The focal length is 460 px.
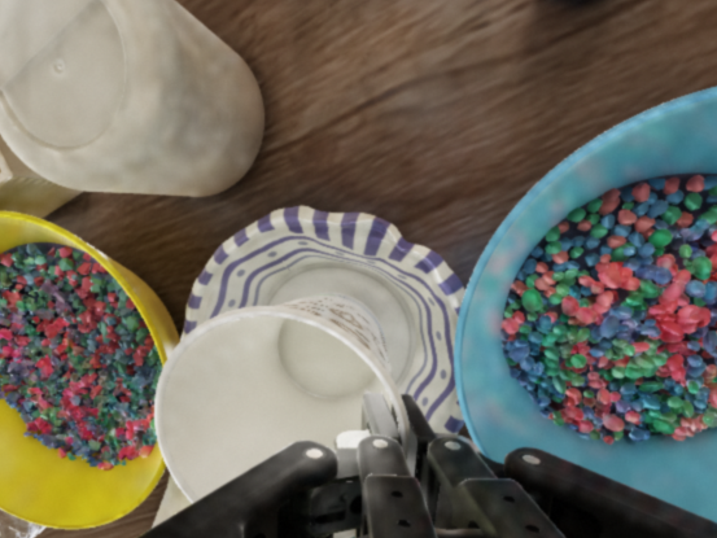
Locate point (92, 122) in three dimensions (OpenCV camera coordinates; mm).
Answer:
(-92, -49, 156)

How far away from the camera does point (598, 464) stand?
0.728ft

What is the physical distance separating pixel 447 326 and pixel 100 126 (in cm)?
16.3

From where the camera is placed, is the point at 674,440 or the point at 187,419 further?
the point at 674,440

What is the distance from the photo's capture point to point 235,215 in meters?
0.26

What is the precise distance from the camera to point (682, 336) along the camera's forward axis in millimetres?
217

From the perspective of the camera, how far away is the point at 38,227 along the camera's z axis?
0.21m

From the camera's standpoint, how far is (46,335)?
25.2 centimetres

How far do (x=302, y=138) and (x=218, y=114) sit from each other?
0.06 meters

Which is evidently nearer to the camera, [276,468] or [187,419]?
[276,468]

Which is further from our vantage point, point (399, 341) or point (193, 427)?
point (399, 341)

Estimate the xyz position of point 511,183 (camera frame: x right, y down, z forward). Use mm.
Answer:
(69, -37, 243)

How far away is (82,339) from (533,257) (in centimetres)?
24.2

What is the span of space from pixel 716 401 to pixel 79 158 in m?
0.28

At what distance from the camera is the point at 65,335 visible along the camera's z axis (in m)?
0.25

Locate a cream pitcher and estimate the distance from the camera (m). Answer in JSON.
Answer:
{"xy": [84, 22], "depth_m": 0.153}

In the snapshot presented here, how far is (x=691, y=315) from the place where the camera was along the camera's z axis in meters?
0.21

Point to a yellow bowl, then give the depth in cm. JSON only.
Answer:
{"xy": [34, 436], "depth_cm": 25.8}

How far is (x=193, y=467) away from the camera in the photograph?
0.16 metres
